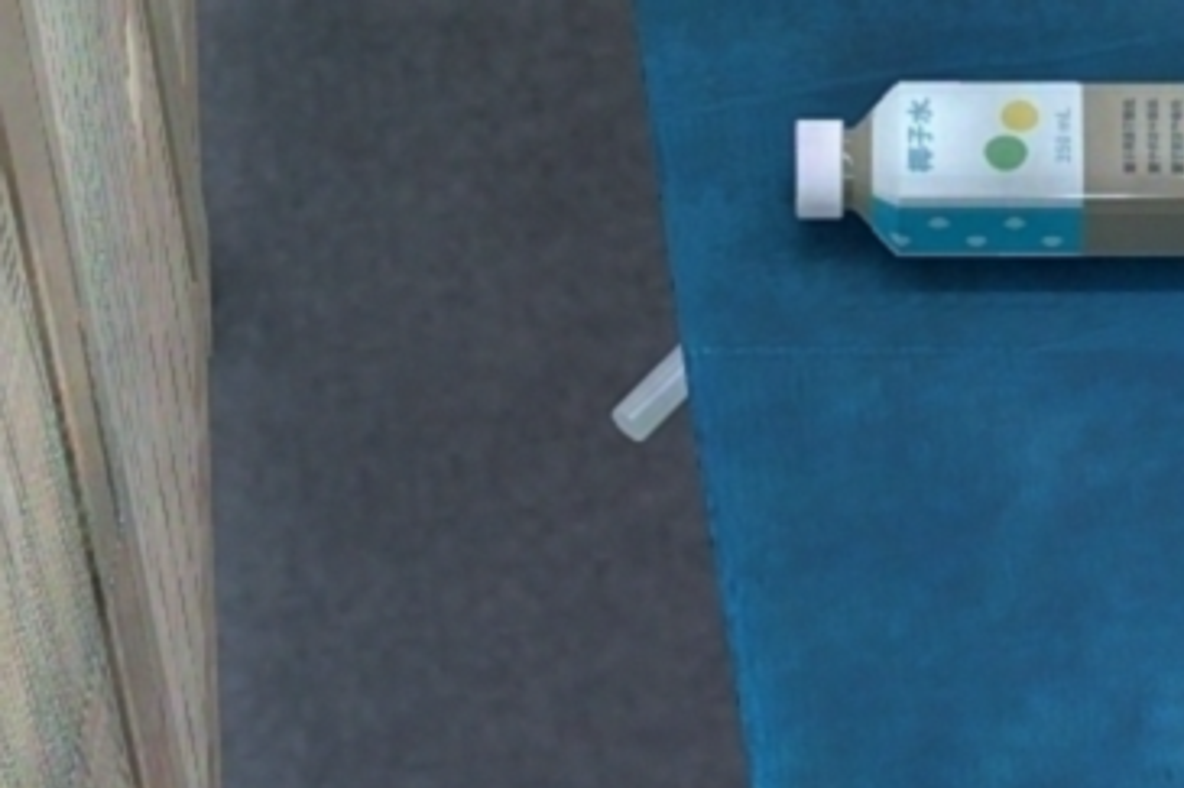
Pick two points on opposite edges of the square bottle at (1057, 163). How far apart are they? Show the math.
Actual size: about 7.1 cm
Endpoints: (1057, 85), (1057, 256)
Apparent size = 256 - 85 = 171 px
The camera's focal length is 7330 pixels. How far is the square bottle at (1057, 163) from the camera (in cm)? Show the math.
Depth = focal length * actual size / apparent size = 7330 * 7.1 / 171 = 304.3 cm
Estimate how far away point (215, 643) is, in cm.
369.4
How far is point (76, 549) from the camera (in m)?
3.001
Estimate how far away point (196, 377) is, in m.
3.725
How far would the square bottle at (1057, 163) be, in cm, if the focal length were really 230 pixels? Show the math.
Depth = focal length * actual size / apparent size = 230 * 7.1 / 171 = 9.5 cm
